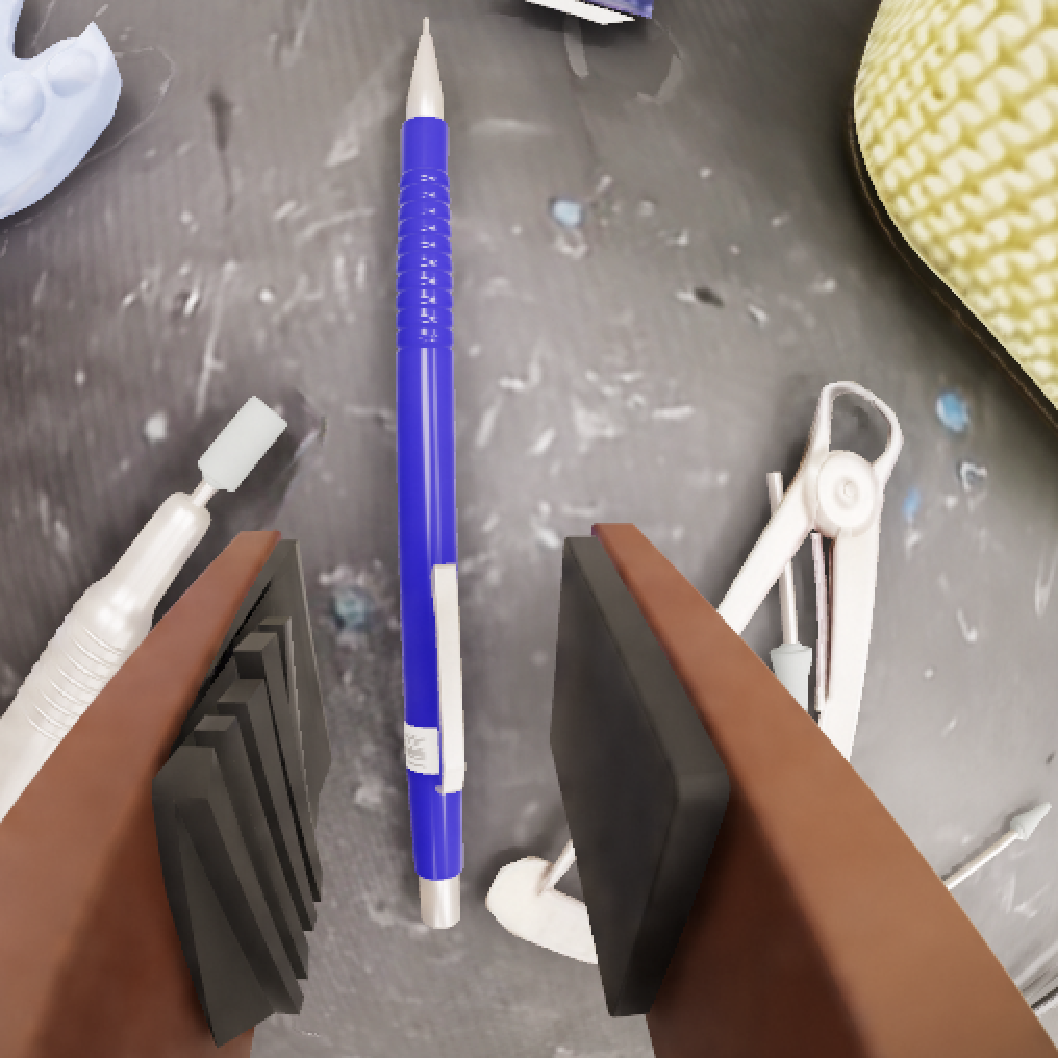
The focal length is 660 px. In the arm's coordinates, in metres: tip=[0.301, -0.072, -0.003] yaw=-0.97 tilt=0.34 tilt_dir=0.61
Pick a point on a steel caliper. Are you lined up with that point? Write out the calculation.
Steel caliper: at (832, 477)
Where the gripper would land: (440, 623)
Gap right in the image ~ 0.059 m
Gap up in the image ~ 0.020 m
Image right, in the arm's axes = (cos(yaw), sin(yaw)) = (cos(-0.97), sin(-0.97)) = (0.565, -0.825)
Image up, in the arm's axes = (-sin(yaw), cos(yaw)) = (0.825, 0.565)
Move = gap right * image right + gap up * image up = 0.059 * (0.565, -0.825) + 0.020 * (0.825, 0.565) = (0.050, -0.037) m
Target = tip + move = (0.301, -0.072) + (0.050, -0.037) = (0.351, -0.109) m
Distance to move = sqrt(0.050**2 + (-0.037)**2) = 0.062 m
Lined up (within 0.02 m)? 0.062 >= 0.02, so no
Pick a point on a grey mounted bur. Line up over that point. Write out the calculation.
Grey mounted bur: at (234, 463)
Where the gripper would land: (440, 623)
Gap right in the image ~ -0.026 m
Gap up in the image ~ 0.021 m
Image right, in the arm's axes = (cos(yaw), sin(yaw)) = (cos(-0.97), sin(-0.97)) = (0.565, -0.825)
Image up, in the arm's axes = (-sin(yaw), cos(yaw)) = (0.825, 0.565)
Move = gap right * image right + gap up * image up = -0.026 * (0.565, -0.825) + 0.021 * (0.825, 0.565) = (0.003, 0.033) m
Target = tip + move = (0.301, -0.072) + (0.003, 0.033) = (0.304, -0.039) m
Distance to move = sqrt(0.003**2 + 0.033**2) = 0.033 m
Lined up before moving (within 0.02 m)? 0.033 >= 0.02, so no
